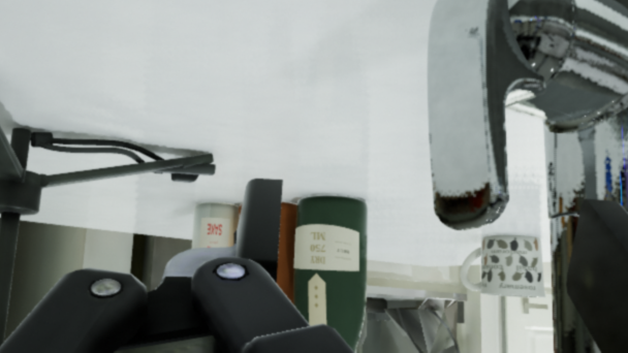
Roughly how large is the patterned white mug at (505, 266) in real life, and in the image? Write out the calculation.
Real span ≈ 12.8 cm
Edges: (461, 266), (543, 266)
Span in the image = 543 − 461 = 82 px
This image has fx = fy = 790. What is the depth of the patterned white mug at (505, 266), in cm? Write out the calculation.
Depth = focal length × real span / span in the image = 790 × 12.8 / 82 = 123.3 cm
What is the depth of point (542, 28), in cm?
21.6
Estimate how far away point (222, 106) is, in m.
0.577
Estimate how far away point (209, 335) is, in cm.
11.7
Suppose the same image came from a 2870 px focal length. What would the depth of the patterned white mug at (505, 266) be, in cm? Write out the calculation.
Depth = focal length × real span / span in the image = 2870 × 12.8 / 82 = 448.0 cm
